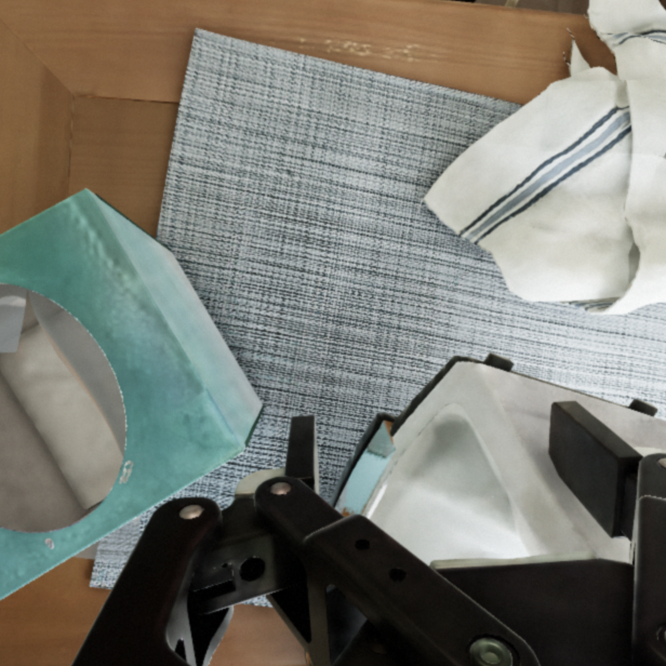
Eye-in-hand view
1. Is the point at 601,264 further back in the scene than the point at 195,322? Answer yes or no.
yes
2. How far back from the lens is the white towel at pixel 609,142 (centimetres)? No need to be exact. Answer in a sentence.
The image puts the white towel at pixel 609,142 at a depth of 30 centimeters.
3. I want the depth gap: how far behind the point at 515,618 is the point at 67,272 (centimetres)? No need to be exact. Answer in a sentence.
The camera's distance to the point at 67,272 is greater than its distance to the point at 515,618 by 10 centimeters.
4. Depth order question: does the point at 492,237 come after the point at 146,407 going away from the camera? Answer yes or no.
yes
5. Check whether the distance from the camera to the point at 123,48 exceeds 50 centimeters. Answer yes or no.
no
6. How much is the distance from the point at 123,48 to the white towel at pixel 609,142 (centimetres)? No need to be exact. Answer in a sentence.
Going straight from the point at 123,48 to the white towel at pixel 609,142 covers 29 centimeters.
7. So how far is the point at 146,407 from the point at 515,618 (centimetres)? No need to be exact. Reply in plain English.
Straight-line distance, the point at 146,407 to the point at 515,618: 13 centimeters.
